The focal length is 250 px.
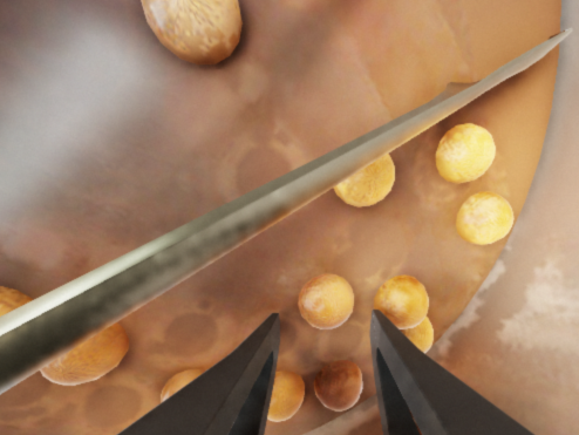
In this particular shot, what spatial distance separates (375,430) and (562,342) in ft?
0.322

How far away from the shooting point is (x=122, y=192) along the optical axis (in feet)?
0.321

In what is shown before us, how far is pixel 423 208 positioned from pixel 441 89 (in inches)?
1.94

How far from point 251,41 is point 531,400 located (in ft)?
0.570

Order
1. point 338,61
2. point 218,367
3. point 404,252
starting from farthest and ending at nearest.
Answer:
point 404,252 → point 338,61 → point 218,367

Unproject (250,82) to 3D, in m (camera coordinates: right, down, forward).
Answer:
(-0.012, -0.046, 0.091)

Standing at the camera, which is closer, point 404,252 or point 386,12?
point 386,12

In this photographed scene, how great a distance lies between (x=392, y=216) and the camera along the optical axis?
0.109 meters

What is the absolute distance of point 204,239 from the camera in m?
0.035

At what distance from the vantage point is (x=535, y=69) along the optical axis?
0.316 ft

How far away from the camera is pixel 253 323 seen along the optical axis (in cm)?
11.7

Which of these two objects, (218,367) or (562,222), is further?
(562,222)

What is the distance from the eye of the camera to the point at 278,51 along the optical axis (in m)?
0.089

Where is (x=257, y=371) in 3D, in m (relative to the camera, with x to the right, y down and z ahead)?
(-0.009, 0.048, 0.078)

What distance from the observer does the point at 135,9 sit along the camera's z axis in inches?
3.32

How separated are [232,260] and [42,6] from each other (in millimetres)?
93

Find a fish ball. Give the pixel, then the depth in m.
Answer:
(328, 293), 0.105 m

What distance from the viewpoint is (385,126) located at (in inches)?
2.76
